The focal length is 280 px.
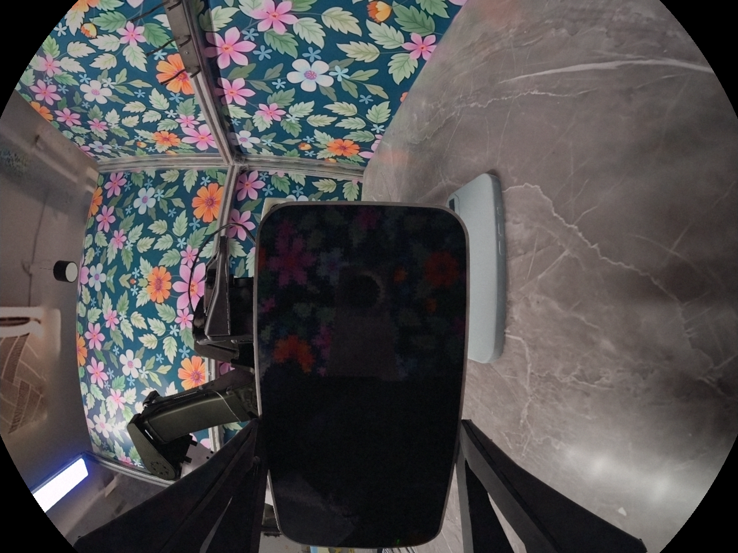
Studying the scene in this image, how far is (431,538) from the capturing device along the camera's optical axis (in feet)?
0.27

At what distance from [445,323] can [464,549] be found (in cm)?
8.6

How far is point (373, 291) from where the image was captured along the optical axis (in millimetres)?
87

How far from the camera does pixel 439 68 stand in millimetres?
295

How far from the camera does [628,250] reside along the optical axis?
92mm

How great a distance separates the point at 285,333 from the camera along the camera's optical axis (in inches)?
3.36

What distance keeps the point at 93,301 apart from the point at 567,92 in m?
1.12

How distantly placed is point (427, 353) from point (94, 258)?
103.9 cm

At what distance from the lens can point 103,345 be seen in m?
0.57

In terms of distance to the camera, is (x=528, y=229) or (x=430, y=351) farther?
(x=528, y=229)

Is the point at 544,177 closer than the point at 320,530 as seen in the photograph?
No

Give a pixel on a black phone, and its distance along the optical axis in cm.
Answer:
(403, 288), 8.7 cm

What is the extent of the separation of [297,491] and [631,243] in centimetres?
18.3

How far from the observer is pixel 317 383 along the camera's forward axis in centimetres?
8.5

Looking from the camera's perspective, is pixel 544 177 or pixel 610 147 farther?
pixel 544 177

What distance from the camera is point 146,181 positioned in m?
0.64

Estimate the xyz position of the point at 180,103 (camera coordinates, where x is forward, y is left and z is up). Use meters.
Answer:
(0.431, 0.419, 0.385)

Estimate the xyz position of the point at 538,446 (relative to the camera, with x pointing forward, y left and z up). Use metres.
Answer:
(0.129, -0.107, -0.108)
